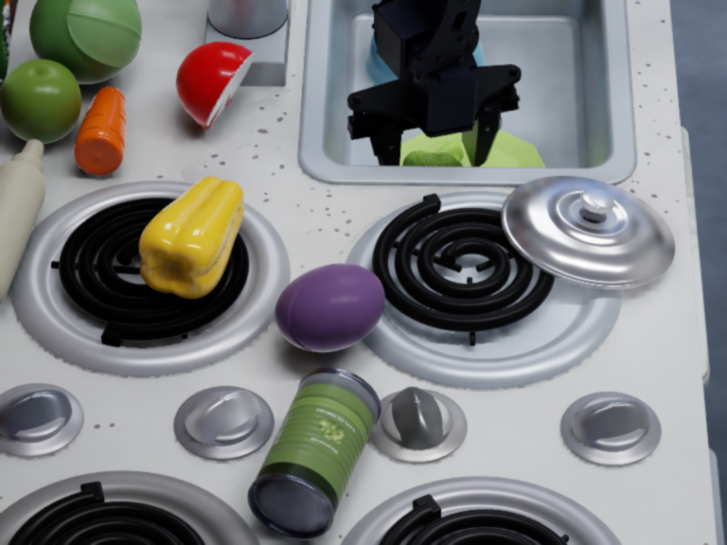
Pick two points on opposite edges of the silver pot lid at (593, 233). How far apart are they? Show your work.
Physical size ≈ 9.8 cm
Endpoints: (503, 204), (672, 260)
Size in the image = sqrt((672 - 503)^2 + (260 - 204)^2) = 178 px
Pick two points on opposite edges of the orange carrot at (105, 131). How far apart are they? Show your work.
Physical size ≈ 2.7 cm
Endpoints: (81, 123), (125, 138)
Size in the image = sqrt((125 - 81)^2 + (138 - 123)^2) = 46 px
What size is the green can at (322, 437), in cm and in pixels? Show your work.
Physical size ≈ 8.9 cm
Endpoints: (278, 533), (353, 373)
Size in the image = sqrt((353 - 278)^2 + (533 - 373)^2) = 177 px
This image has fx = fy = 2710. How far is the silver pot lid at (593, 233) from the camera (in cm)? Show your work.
Depth = focal length * physical size / size in the image = 2710 * 9.8 / 178 = 149.2 cm
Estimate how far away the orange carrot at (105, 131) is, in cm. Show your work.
Depth = focal length * physical size / size in the image = 2710 * 2.7 / 46 = 159.1 cm
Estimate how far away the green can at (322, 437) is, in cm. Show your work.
Depth = focal length * physical size / size in the image = 2710 * 8.9 / 177 = 136.3 cm
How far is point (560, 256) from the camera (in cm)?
145.7
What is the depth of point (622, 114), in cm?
157.4
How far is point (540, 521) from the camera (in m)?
1.351
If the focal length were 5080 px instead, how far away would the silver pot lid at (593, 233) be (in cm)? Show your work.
Depth = focal length * physical size / size in the image = 5080 * 9.8 / 178 = 279.7 cm
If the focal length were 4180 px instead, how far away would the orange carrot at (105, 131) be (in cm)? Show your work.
Depth = focal length * physical size / size in the image = 4180 * 2.7 / 46 = 245.3 cm
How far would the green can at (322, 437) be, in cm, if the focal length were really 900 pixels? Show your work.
Depth = focal length * physical size / size in the image = 900 * 8.9 / 177 = 45.3 cm
